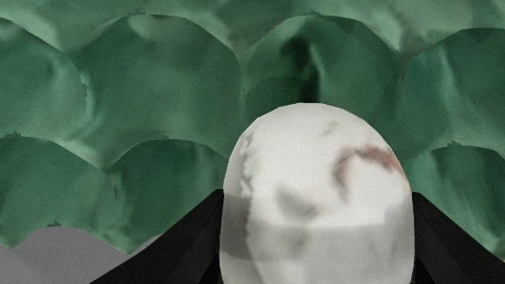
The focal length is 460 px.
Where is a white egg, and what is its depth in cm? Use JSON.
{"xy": [287, 263], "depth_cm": 8.8}
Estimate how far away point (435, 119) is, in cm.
17.1
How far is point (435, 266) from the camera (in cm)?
8.5
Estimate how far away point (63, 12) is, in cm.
13.3
